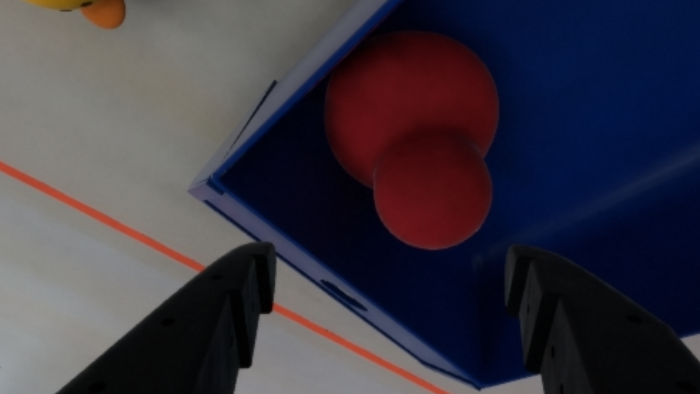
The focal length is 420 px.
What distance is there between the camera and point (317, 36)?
0.372 feet

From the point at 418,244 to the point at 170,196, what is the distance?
10.8cm

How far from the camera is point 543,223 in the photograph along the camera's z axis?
138mm

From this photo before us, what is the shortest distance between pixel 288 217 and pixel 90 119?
9.4 cm

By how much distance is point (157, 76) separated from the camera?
0.13 meters

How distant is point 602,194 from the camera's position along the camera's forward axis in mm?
129

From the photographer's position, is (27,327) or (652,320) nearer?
(652,320)

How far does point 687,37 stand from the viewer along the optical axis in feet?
0.33

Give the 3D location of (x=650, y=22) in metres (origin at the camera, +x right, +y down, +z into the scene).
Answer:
(0.068, -0.040, 0.100)

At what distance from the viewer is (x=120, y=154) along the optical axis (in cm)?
14.9

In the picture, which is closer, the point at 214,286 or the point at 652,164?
the point at 214,286

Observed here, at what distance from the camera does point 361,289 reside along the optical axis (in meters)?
0.10

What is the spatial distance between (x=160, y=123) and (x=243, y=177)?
0.06m

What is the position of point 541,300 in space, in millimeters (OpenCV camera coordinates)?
(25, 13, 56)

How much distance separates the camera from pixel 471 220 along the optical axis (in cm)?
9.0

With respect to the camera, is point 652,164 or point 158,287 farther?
point 158,287

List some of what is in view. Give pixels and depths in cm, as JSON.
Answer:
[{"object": "red duck", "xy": [417, 87], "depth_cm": 9.5}]

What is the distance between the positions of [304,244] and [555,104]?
3.00 inches
